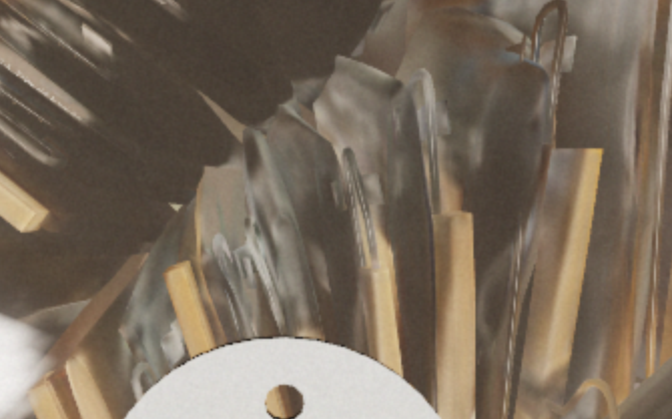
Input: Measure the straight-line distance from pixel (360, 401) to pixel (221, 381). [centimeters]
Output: ~1.8 cm
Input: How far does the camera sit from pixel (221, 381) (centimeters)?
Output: ~8.9 cm
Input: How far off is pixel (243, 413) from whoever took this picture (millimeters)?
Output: ~90 mm
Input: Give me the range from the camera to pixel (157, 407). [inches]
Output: ~3.5 in
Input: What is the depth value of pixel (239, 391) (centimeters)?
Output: ~8.9 cm
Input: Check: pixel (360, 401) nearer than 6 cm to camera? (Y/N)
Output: N
